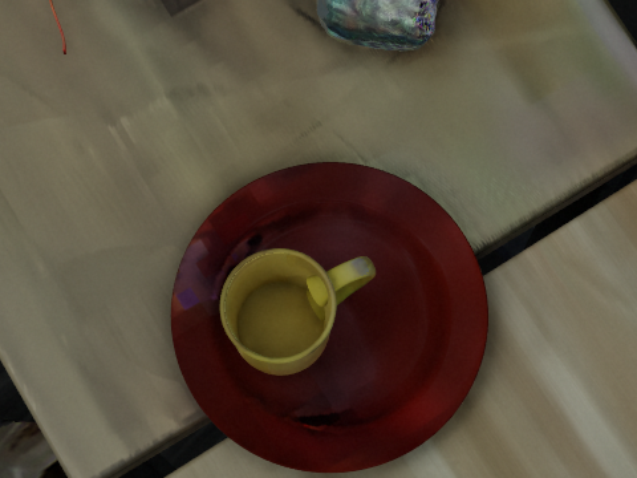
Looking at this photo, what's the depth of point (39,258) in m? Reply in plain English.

Approximately 1.45 meters.

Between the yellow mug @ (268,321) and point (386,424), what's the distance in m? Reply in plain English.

About 0.13 meters.

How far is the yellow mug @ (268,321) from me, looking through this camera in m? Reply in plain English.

The camera is 1.42 meters from the yellow mug @ (268,321).

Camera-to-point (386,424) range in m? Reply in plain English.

Its depth is about 1.40 meters.

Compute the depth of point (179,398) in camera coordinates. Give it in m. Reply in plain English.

The camera is 1.43 meters from point (179,398).

